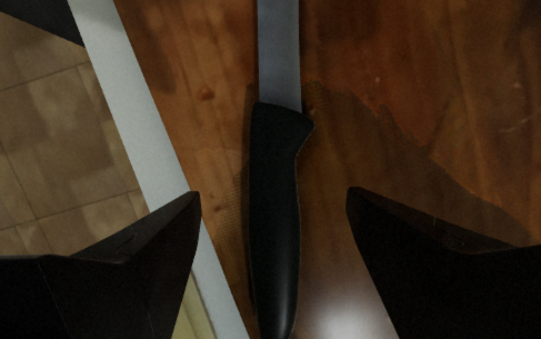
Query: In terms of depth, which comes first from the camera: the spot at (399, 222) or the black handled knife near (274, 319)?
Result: The spot at (399, 222).
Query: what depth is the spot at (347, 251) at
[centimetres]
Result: 17.1 cm.
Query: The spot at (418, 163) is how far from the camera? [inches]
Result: 6.5 in.
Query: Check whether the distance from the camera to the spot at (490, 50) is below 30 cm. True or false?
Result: True.
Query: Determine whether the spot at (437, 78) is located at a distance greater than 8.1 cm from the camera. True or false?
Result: True.
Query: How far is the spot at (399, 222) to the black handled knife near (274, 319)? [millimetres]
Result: 106 mm.
